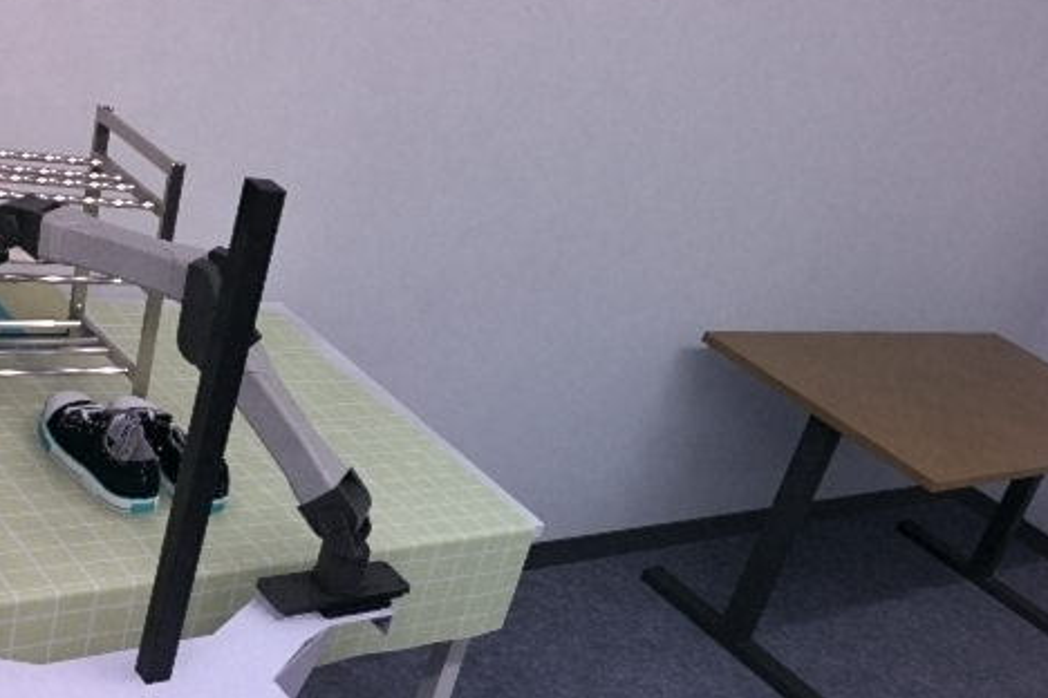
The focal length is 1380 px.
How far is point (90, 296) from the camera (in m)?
2.350
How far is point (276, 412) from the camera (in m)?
1.666
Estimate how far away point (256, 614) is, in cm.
170.3
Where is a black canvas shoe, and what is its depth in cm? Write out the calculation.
Pixel: (63, 430)
Endpoints: (78, 480), (138, 415)
Apparent size = √((138 − 78)² + (480 − 415)²) = 88 px
Real size ≈ 11.5 cm
Distance = focal length × real size ÷ apparent size = 1380 × 11.5 ÷ 88 = 180.3 cm
